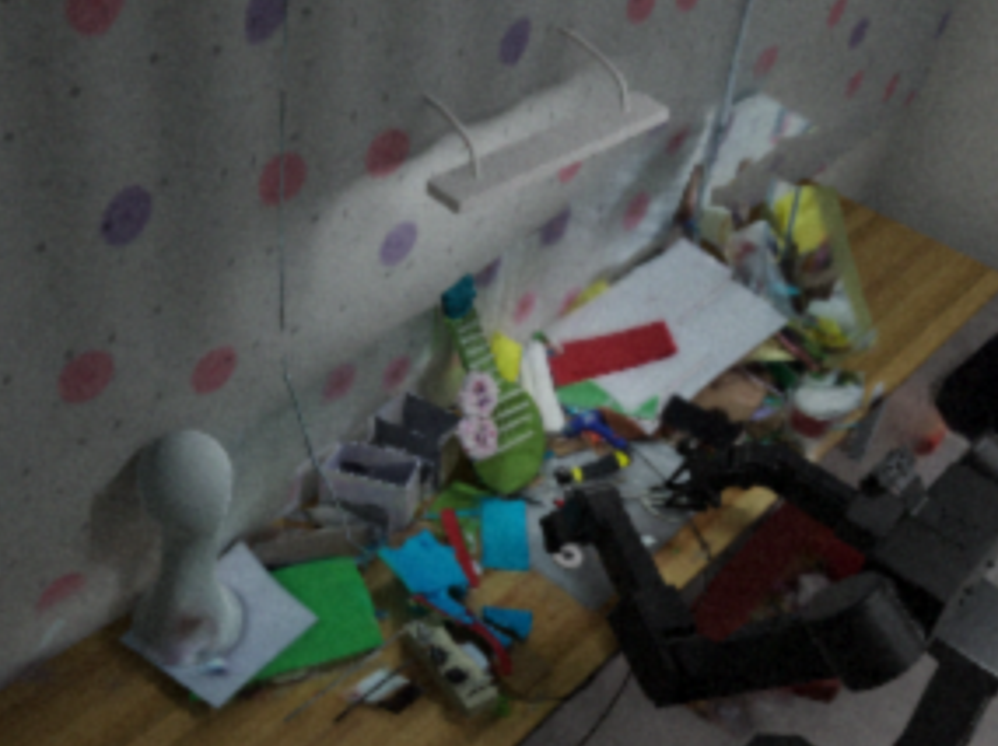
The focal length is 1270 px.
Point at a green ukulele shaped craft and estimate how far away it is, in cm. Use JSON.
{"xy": [484, 425], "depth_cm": 234.8}
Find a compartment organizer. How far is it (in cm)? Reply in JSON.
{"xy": [379, 495], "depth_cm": 228.2}
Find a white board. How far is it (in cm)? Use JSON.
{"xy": [691, 274], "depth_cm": 282.1}
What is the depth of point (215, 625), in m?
2.06
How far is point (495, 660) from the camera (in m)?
2.11
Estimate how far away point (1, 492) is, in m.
1.79
